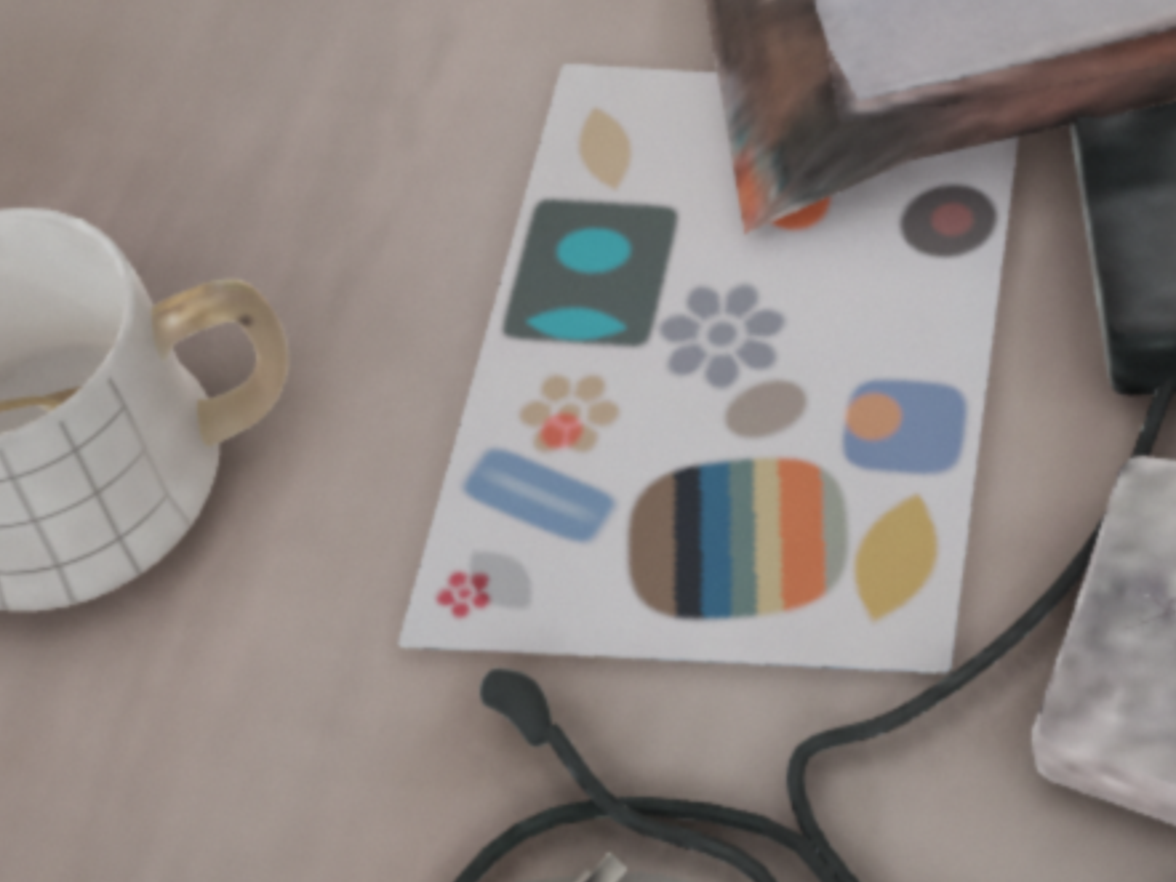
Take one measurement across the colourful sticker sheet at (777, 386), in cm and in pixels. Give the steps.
Physical span ≈ 14.3 cm
Opposite edges: (480, 349), (983, 413)
Span in the image = √((983 − 480)² + (413 − 349)²) = 507 px
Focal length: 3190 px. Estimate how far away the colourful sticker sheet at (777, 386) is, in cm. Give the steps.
Distance = focal length × physical span ÷ span in the image = 3190 × 14.3 ÷ 507 = 90.0 cm
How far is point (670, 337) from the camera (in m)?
0.88
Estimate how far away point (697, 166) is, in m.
0.92
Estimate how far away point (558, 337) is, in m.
0.89
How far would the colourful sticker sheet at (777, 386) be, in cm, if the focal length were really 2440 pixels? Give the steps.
Distance = focal length × physical span ÷ span in the image = 2440 × 14.3 ÷ 507 = 68.8 cm
